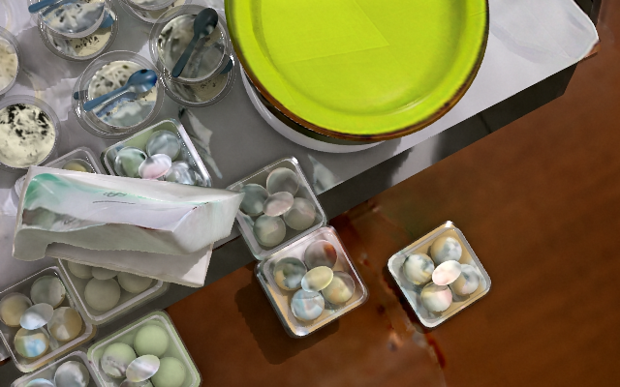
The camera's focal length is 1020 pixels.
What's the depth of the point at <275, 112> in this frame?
39.3 inches
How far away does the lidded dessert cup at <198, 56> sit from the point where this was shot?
39.0 inches
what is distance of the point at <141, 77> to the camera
38.3 inches
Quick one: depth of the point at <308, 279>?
39.0 inches
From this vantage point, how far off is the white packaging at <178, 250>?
34.0 inches
